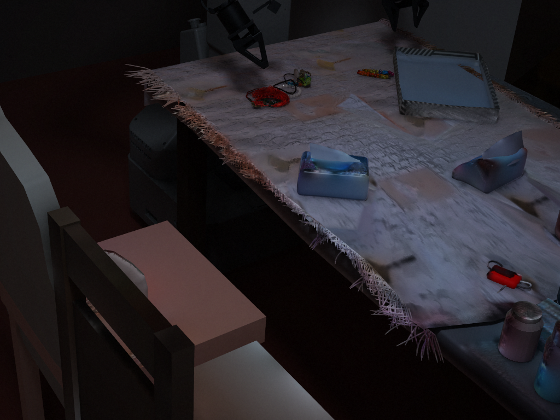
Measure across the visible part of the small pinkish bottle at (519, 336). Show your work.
Physical size ≈ 5.5 cm
Edge pixels: (501, 331), (538, 342)
Apparent size = √((538 − 501)² + (342 − 331)²) = 39 px
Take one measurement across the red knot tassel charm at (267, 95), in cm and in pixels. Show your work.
Physical size ≈ 9.8 cm
Edge pixels: (246, 97), (288, 95)
Apparent size = √((288 − 246)² + (97 − 95)²) = 42 px
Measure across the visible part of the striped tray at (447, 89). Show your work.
Physical size ≈ 24.0 cm
Edge pixels: (395, 81), (493, 88)
Apparent size = √((493 − 395)² + (88 − 81)²) = 98 px
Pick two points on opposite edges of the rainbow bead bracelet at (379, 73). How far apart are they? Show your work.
Physical size ≈ 9.2 cm
Edge pixels: (357, 71), (393, 75)
Apparent size = √((393 − 357)² + (75 − 71)²) = 36 px
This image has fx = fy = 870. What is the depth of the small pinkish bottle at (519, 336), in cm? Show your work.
Depth = focal length × physical size / apparent size = 870 × 5.5 / 39 = 122.7 cm
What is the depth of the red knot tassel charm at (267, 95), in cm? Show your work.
Depth = focal length × physical size / apparent size = 870 × 9.8 / 42 = 203.0 cm
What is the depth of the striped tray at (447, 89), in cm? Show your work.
Depth = focal length × physical size / apparent size = 870 × 24.0 / 98 = 213.1 cm
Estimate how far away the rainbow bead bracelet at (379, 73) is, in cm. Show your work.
Depth = focal length × physical size / apparent size = 870 × 9.2 / 36 = 222.3 cm
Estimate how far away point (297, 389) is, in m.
1.651
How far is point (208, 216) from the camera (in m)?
2.516
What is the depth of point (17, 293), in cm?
175.0
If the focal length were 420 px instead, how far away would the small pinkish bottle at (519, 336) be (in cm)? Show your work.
Depth = focal length × physical size / apparent size = 420 × 5.5 / 39 = 59.2 cm
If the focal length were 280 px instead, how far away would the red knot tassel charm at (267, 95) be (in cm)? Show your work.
Depth = focal length × physical size / apparent size = 280 × 9.8 / 42 = 65.3 cm
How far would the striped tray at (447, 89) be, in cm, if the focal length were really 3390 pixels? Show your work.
Depth = focal length × physical size / apparent size = 3390 × 24.0 / 98 = 830.2 cm
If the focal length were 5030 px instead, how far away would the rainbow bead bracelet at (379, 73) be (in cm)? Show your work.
Depth = focal length × physical size / apparent size = 5030 × 9.2 / 36 = 1285.4 cm
